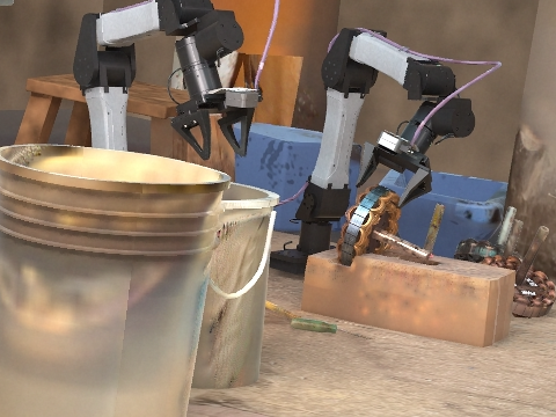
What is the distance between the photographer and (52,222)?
2.769 metres

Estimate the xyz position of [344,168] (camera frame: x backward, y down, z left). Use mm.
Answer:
(-4167, -78, -130)

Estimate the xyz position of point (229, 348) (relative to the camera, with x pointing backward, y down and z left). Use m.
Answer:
(-3.218, 0.210, 0.072)

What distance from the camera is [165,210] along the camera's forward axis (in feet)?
9.108

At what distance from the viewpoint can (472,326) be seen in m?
3.740

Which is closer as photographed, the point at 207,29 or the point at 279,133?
the point at 207,29

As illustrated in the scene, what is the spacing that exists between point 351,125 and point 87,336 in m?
1.447

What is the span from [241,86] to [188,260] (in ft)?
8.317

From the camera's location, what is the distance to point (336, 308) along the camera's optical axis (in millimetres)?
3844

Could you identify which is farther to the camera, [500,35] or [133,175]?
[500,35]

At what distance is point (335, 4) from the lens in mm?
5576

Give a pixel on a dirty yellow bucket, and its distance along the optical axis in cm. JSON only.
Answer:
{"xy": [129, 235], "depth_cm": 276.3}

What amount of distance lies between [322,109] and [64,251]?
113.71 inches

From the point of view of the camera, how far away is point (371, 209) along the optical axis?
381.9 centimetres

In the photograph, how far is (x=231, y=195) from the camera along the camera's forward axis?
338.4 centimetres

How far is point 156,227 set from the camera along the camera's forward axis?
2.776 meters

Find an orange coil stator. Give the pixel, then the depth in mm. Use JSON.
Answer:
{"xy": [429, 242], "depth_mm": 4326}

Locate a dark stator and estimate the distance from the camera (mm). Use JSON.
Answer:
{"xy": [509, 248], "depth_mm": 4187}

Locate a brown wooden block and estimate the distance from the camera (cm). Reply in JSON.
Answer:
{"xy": [377, 283], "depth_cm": 380.4}

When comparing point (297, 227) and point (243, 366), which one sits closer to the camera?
point (243, 366)

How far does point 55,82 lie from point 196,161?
1.007 feet
